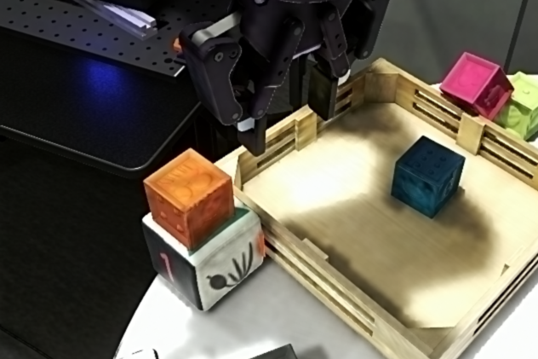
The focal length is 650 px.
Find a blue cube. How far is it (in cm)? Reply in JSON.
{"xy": [432, 181], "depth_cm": 66.5}
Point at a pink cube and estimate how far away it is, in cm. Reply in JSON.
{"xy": [467, 79], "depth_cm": 75.0}
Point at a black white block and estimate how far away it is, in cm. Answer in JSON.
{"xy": [189, 275], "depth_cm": 57.2}
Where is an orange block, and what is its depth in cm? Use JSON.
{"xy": [173, 196], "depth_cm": 54.6}
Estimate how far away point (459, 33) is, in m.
1.744
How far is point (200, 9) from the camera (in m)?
0.928
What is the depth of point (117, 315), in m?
1.426
